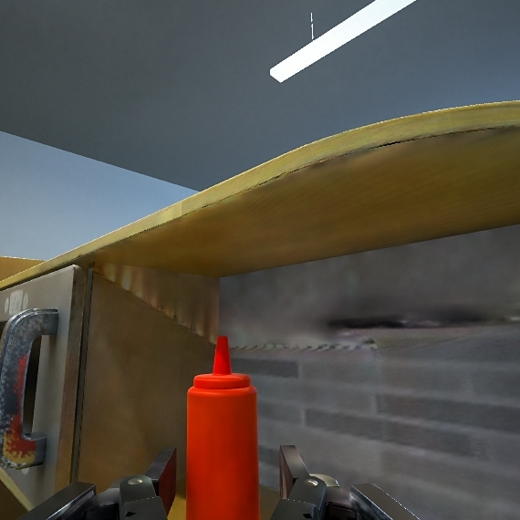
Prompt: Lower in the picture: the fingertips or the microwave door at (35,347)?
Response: The fingertips.

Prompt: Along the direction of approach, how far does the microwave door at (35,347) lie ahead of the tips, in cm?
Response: 15.1 centimeters.

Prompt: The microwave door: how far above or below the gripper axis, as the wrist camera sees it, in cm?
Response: Up by 4.1 centimeters.

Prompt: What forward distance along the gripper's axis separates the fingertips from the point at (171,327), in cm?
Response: 12.9 centimeters.

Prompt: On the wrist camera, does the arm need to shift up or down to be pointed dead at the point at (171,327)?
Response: Up.

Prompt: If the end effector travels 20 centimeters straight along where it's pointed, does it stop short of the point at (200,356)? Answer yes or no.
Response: No.

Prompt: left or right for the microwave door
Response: Left.

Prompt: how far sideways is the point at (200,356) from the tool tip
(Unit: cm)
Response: Left by 3.0 centimeters.

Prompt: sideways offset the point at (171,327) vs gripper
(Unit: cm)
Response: Left by 5.2 centimeters.

